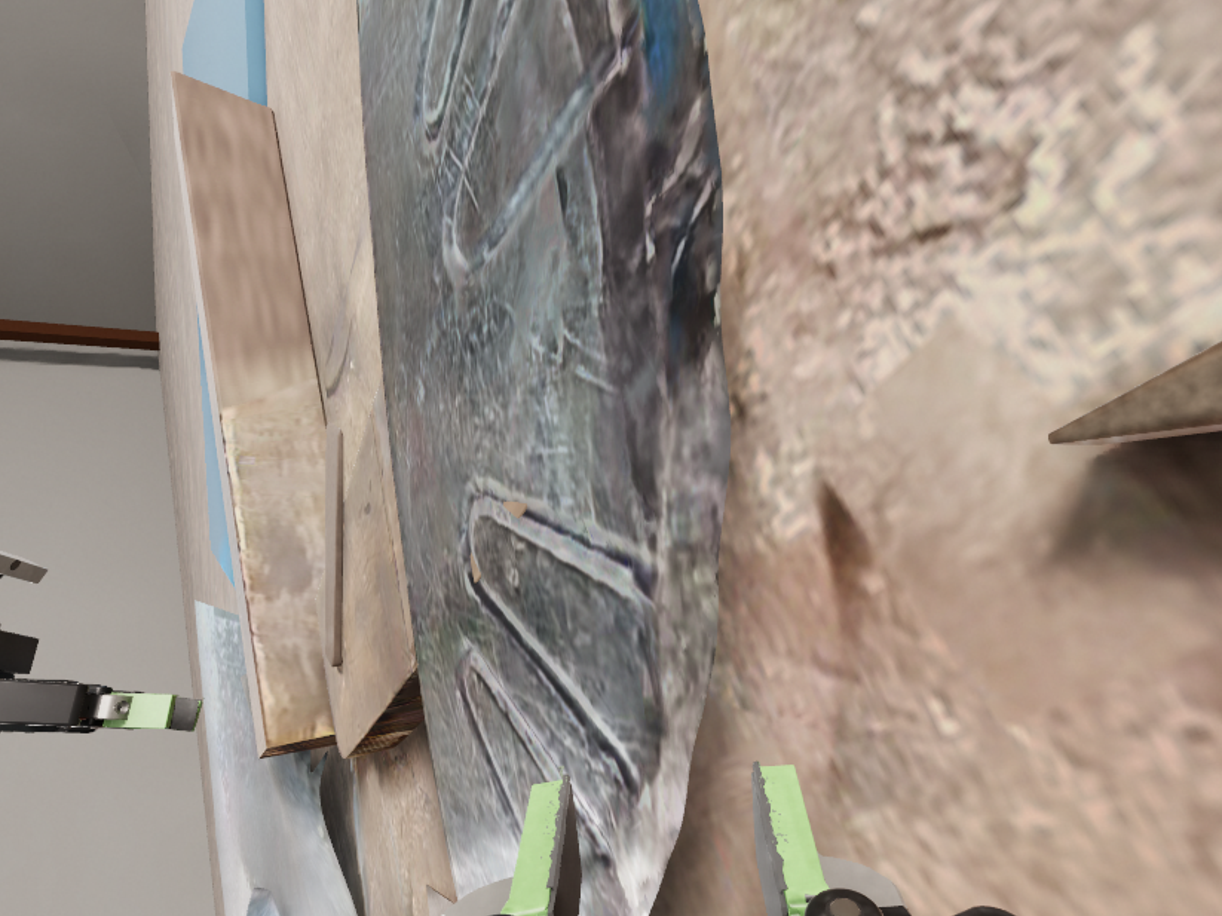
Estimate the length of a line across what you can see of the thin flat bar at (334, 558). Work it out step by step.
Physical size ≈ 17.5 cm
Edge pixels: (334, 423), (334, 666)
Size in pixels = 666 − 423 = 243 px
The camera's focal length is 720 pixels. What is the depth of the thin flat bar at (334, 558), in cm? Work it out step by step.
Distance = focal length × physical size ÷ size in pixels = 720 × 17.5 ÷ 243 = 51.9 cm
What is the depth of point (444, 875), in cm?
49.0
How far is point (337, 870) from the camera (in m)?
0.675
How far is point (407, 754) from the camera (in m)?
0.543
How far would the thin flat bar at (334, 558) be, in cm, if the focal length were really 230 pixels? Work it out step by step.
Distance = focal length × physical size ÷ size in pixels = 230 × 17.5 ÷ 243 = 16.6 cm
